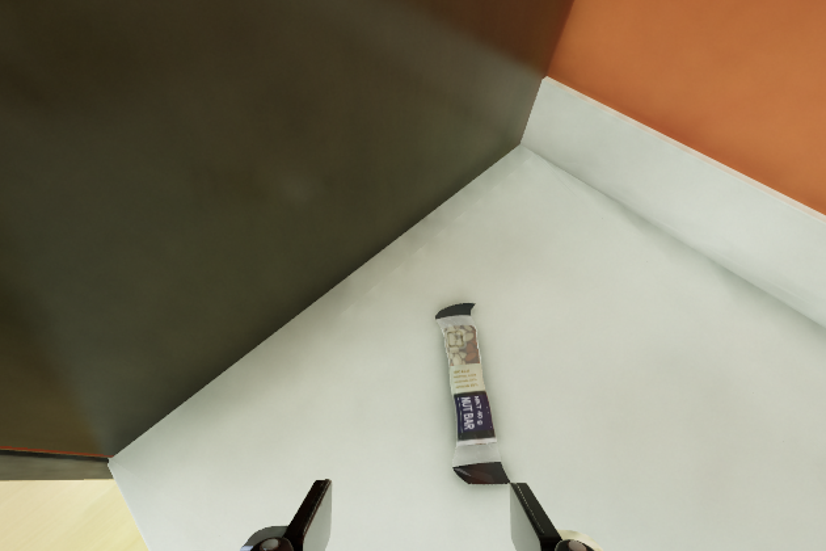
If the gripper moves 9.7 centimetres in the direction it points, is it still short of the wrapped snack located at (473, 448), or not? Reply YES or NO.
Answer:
YES
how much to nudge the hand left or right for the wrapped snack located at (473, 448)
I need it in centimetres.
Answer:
4.6 centimetres right.
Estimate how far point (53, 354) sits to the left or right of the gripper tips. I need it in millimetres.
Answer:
214 millimetres left or so.
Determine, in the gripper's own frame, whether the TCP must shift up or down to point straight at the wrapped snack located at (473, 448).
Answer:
The gripper should go down.
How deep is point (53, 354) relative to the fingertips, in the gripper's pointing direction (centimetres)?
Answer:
5.0 centimetres from the fingertips.
